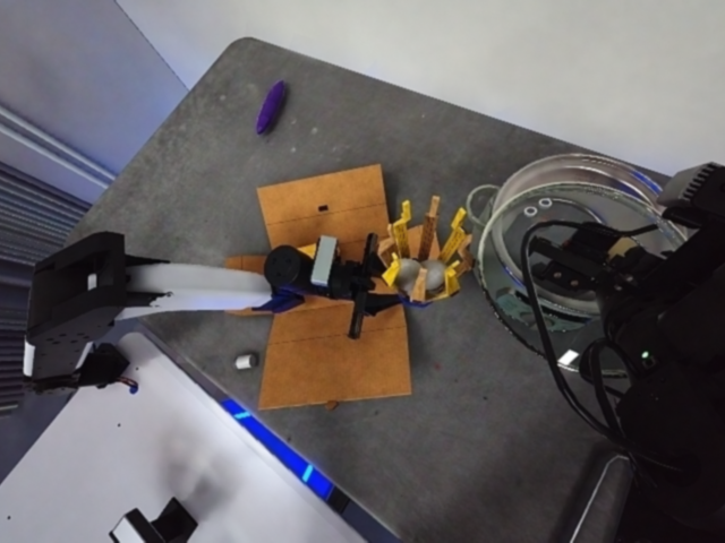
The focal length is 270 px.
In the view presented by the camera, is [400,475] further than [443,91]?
No

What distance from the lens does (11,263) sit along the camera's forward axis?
3.748 feet

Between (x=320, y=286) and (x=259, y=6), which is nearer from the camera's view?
(x=320, y=286)

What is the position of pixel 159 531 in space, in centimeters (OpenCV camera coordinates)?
(-31.4, 39.9, 41.7)

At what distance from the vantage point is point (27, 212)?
105.6 cm

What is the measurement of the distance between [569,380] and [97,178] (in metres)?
1.80

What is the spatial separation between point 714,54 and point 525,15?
24.1 cm

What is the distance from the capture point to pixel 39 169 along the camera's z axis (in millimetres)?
1035

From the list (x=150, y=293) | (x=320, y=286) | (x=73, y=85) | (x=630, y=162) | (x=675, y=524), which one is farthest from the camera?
(x=73, y=85)

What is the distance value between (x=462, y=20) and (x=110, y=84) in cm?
138.8

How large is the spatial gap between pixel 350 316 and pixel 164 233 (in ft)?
1.61

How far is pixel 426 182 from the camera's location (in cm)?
57.7

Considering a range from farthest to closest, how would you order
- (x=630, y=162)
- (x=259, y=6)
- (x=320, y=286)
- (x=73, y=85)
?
(x=73, y=85) > (x=259, y=6) > (x=630, y=162) > (x=320, y=286)

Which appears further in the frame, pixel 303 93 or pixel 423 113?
pixel 303 93

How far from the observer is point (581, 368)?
217 millimetres

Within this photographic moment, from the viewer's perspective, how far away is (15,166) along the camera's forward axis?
3.218ft

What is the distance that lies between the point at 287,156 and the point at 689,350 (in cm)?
68.8

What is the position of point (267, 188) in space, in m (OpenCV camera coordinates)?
(-0.190, -0.167, 0.544)

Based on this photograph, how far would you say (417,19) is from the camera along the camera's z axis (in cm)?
50.7

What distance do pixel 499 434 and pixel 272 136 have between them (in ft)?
2.54

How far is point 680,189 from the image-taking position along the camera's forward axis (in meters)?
0.15

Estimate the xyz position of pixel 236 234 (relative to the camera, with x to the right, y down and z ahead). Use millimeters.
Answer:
(-283, -83, 606)

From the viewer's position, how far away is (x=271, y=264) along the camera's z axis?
1.274 ft
